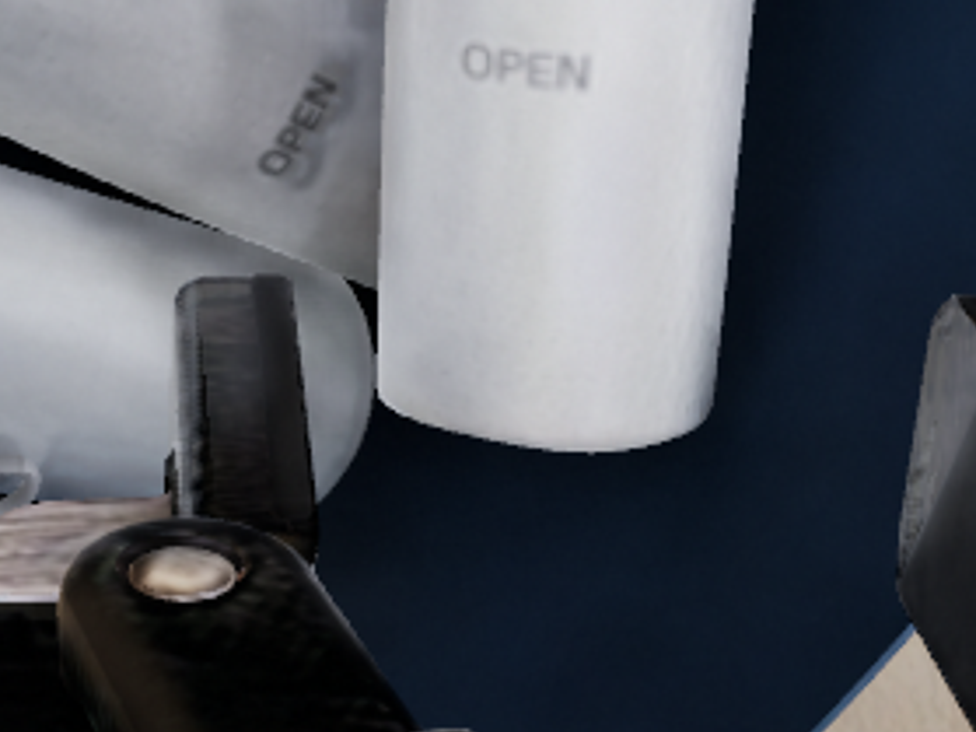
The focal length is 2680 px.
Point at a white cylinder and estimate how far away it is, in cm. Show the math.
Location: (550, 260)
Opposite edges: (382, 144), (737, 159)
Size in the image = √((737 − 382)² + (159 − 144)²) = 355 px
Physical size ≈ 3.2 cm
Depth = focal length × physical size ÷ size in the image = 2680 × 3.2 ÷ 355 = 24.2 cm
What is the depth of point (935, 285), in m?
0.249
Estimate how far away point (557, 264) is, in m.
0.239
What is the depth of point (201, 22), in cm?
24.6
